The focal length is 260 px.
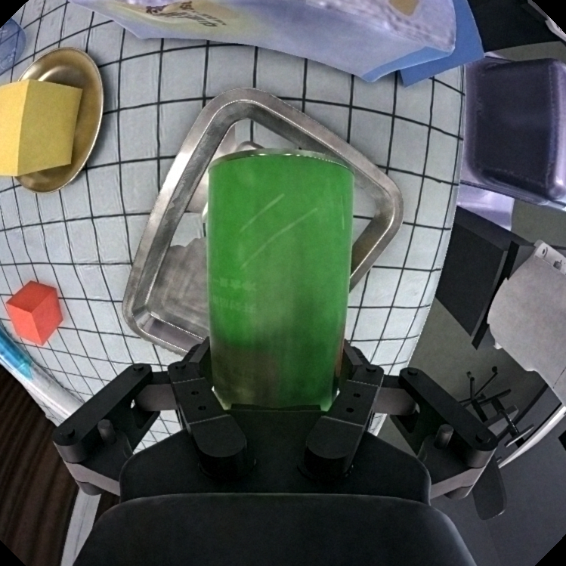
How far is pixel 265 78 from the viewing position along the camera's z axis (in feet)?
0.51

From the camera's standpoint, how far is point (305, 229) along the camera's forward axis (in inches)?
3.48

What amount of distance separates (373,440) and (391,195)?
183 mm

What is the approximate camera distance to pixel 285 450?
0.06 meters

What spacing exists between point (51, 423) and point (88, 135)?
2.194 feet

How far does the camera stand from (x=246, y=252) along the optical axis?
0.296ft

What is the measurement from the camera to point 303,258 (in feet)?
0.29

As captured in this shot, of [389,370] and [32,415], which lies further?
[32,415]

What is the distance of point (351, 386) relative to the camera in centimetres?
8.4

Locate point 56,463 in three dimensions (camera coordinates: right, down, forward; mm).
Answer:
(-545, 435, 348)

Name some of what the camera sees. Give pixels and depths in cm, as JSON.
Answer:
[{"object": "green can", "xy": [283, 292], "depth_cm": 9.1}, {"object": "red-orange block", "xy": [36, 316], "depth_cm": 18.9}]

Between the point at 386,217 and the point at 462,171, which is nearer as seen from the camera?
the point at 386,217

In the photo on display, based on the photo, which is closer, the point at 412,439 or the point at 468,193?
the point at 412,439

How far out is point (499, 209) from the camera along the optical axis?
1.923 feet

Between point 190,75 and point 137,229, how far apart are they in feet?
0.45

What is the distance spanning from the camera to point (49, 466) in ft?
1.06

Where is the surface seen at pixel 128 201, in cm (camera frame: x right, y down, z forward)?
(-13.3, -7.0, 19.0)

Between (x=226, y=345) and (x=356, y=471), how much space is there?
68 mm
